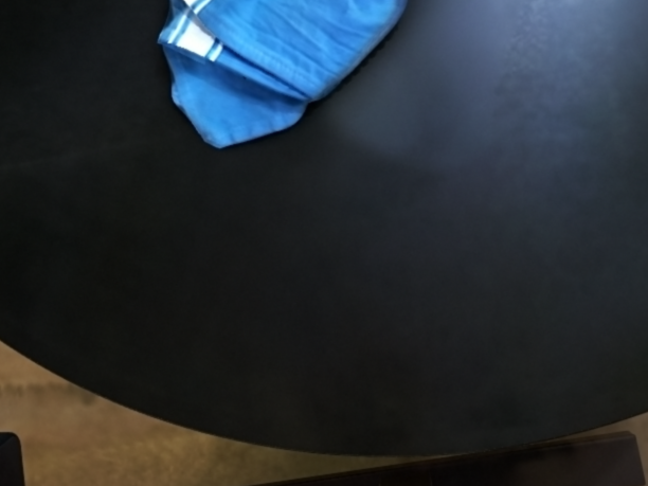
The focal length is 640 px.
Taking the point at column 157, row 191 as the reference, the point at column 45, row 373 is farther away by 80.4 cm.
The point at column 410, row 469 sits deeper in the scene than the point at column 168, row 216, by 52.4 cm.
Comparing the point at column 75, row 470 with the point at column 311, row 315, the object at greater depth is the point at column 75, row 470.
